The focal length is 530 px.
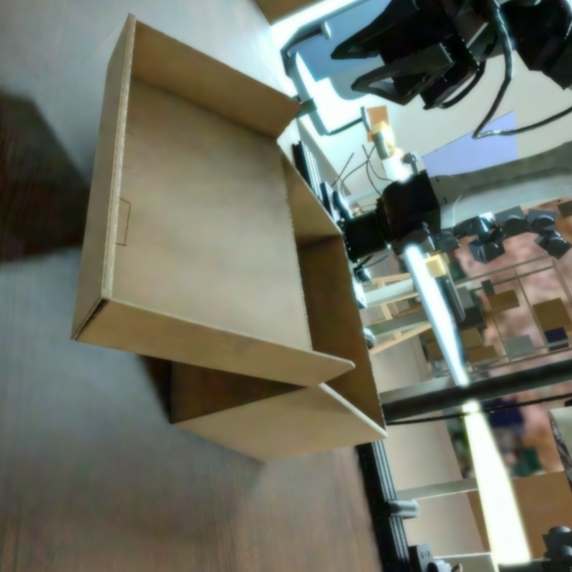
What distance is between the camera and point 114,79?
0.279 m

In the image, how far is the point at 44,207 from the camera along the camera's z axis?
28.2cm

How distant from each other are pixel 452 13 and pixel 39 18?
1.051ft

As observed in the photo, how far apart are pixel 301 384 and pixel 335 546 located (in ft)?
0.950

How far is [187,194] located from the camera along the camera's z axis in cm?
30.7

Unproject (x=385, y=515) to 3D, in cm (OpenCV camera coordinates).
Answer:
(10.8, 25.4, 63.0)

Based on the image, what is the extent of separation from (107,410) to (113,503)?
1.79 inches

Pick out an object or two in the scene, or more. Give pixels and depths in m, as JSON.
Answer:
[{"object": "brown cardboard container", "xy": [236, 277], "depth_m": 0.300}]

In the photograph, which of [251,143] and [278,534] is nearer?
[251,143]

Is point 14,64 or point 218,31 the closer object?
point 14,64

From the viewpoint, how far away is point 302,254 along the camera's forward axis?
507mm

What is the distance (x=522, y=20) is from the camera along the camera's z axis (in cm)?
50.8

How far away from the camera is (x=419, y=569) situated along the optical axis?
59.6 cm

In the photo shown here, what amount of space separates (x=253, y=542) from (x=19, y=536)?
201 millimetres

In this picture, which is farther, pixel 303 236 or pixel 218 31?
pixel 218 31

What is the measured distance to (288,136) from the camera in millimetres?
892

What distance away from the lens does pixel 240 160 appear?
356mm

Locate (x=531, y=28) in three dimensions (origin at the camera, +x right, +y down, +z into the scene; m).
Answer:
(0.238, -0.253, 0.521)
